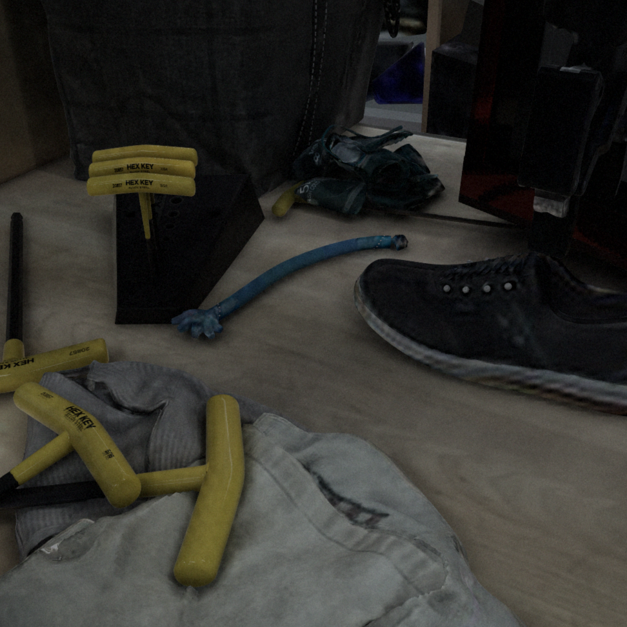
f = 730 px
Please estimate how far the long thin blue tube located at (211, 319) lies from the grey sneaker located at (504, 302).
Approx. 21.9cm.
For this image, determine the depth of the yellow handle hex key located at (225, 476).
Approx. 38.3cm.
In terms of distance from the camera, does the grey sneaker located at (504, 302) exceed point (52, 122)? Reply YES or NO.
NO.
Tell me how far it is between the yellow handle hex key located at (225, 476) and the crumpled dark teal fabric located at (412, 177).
Approx. 44.6cm.
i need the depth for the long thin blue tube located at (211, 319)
Approx. 56.1cm.
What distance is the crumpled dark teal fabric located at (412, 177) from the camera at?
Approx. 74.1cm.
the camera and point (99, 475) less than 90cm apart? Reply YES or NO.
YES.
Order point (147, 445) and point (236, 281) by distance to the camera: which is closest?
Point (147, 445).
